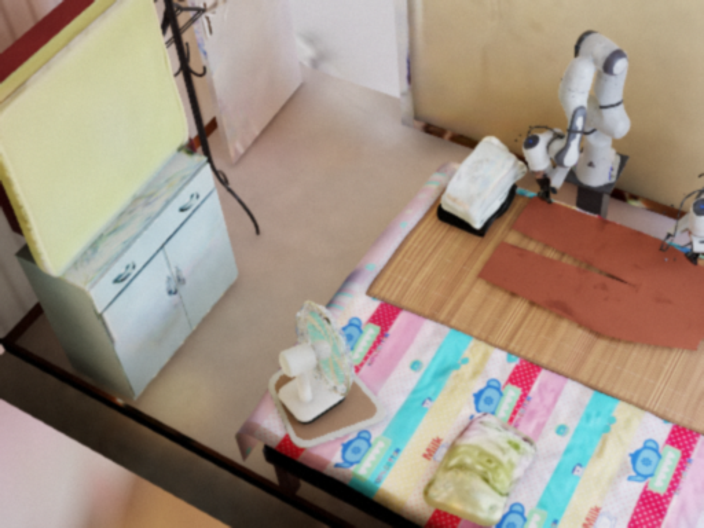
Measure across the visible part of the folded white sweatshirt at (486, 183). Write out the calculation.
Actual size ≈ 20.7 cm
Edges: (462, 163), (500, 195)
Size in pixels = sqrt((500 - 462)^2 + (195 - 163)^2) = 50 px
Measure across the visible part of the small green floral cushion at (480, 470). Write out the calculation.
Actual size ≈ 26.4 cm
Edges: (445, 452), (515, 488)
Size in pixels = sqrt((515 - 445)^2 + (488 - 452)^2) = 79 px
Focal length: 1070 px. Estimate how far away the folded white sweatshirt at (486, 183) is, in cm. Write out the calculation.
Depth = focal length * actual size / size in pixels = 1070 * 20.7 / 50 = 443.0 cm
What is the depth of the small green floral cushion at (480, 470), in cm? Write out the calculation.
Depth = focal length * actual size / size in pixels = 1070 * 26.4 / 79 = 357.6 cm
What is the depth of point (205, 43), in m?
4.902
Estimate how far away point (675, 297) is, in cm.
403.8
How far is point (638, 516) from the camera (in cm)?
348.9
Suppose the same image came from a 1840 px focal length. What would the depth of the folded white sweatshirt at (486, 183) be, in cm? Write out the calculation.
Depth = focal length * actual size / size in pixels = 1840 * 20.7 / 50 = 761.8 cm
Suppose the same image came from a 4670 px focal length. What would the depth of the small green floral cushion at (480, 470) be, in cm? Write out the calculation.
Depth = focal length * actual size / size in pixels = 4670 * 26.4 / 79 = 1560.6 cm
